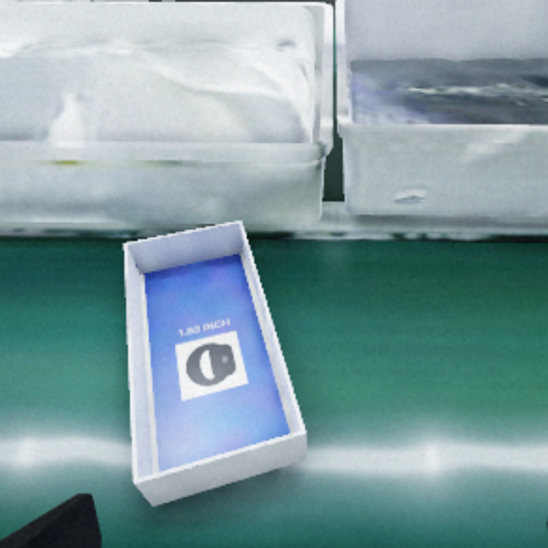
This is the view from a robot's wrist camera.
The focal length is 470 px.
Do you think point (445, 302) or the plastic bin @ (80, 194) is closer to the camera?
point (445, 302)

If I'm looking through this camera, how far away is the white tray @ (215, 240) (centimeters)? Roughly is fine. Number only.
29

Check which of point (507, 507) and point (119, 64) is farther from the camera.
point (119, 64)

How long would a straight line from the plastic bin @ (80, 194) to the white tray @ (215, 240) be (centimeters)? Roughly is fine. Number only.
10

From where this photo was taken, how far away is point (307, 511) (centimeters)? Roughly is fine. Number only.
20

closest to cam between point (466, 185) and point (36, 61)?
point (466, 185)

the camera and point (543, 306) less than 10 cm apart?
no

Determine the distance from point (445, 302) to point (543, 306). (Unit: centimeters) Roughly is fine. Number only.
6

